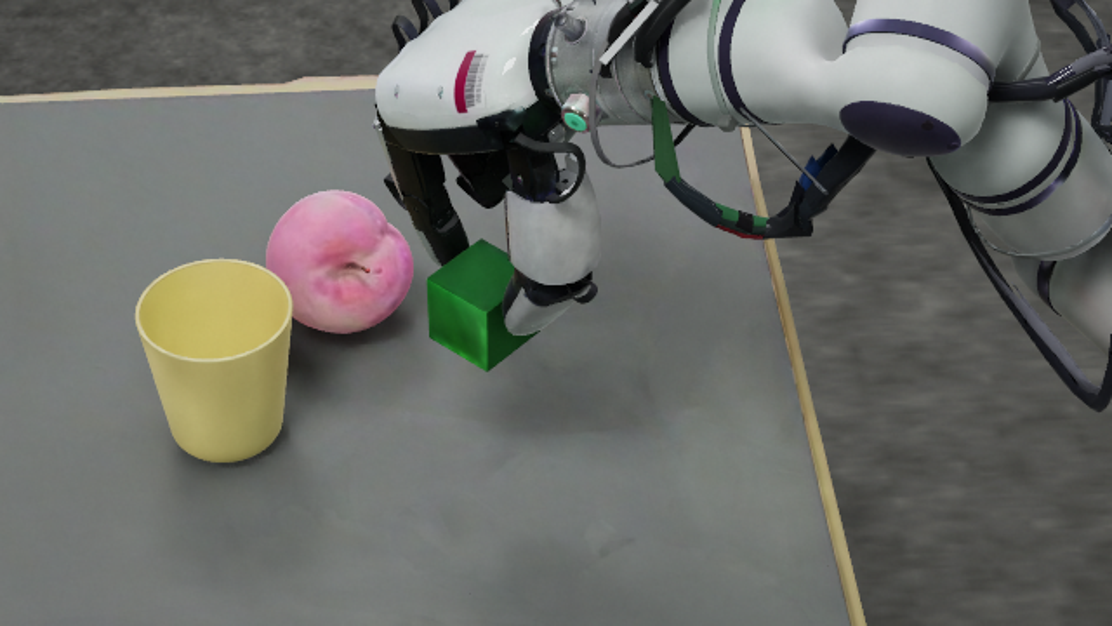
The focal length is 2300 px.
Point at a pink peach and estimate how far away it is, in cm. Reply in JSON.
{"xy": [320, 258], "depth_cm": 120.9}
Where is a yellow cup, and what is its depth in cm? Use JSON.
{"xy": [219, 364], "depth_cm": 111.9}
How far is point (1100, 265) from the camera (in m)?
0.998
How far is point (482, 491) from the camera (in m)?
1.171
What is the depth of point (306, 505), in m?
1.162
